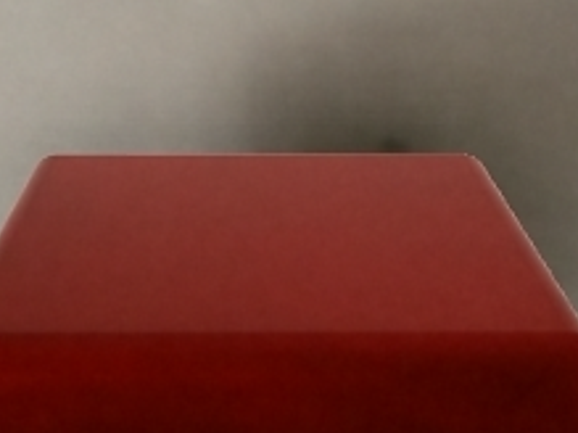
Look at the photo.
Input: For the surface at 558,96 and the surface at 230,349, whose distance to the camera is larger? Answer in a sentence.
Output: In this photo, of the surface at 558,96 and the surface at 230,349, the more distant one is the surface at 558,96.
Input: Where along the depth axis is the surface at 27,381, counting from the camera? Answer in a sentence.
Output: The image puts the surface at 27,381 at a depth of 8.1 cm.
Input: Give the depth of the surface at 286,51 relative to the camera. Answer in a sentence.
Output: The surface at 286,51 has a depth from the camera of 14.8 cm.
Input: Please tell me the depth of the surface at 1,120 as seen from the camera. Answer in a sentence.
Output: The distance between the camera and the surface at 1,120 comes out to 15.0 cm.
Input: How far apart are the surface at 415,96 and the surface at 27,381 in real space, point to point? Answer in a sentence.
Output: The Euclidean distance from the surface at 415,96 to the surface at 27,381 measures 8.2 cm.
Input: what's the real distance the surface at 259,133 to the surface at 1,120
Answer in a sentence.
Output: The surface at 259,133 and the surface at 1,120 are 3.3 cm apart.
Input: How far is the surface at 259,133 from where the picture was taken? Answer in a sentence.
Output: In camera coordinates, the surface at 259,133 has a depth of 15.2 cm.
